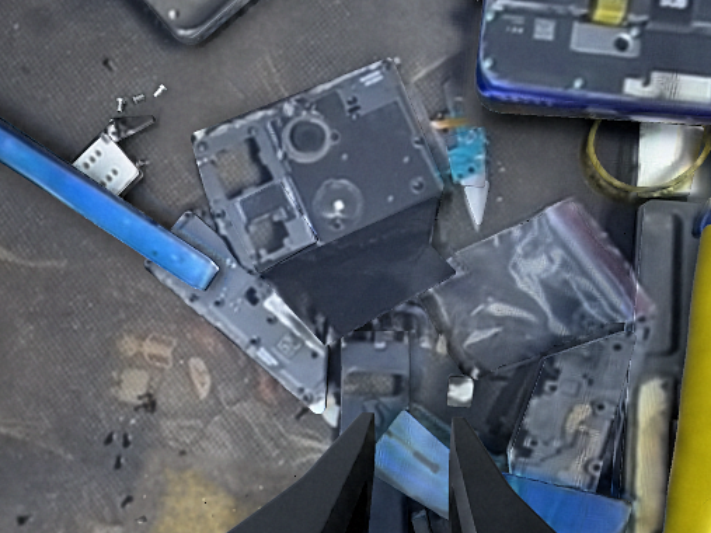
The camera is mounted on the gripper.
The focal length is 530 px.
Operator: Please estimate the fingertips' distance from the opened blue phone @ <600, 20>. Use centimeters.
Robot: 11.6
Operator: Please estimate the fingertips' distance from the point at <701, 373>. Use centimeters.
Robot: 7.1
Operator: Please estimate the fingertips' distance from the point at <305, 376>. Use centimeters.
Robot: 4.7
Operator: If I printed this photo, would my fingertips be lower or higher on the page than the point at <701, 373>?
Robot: lower
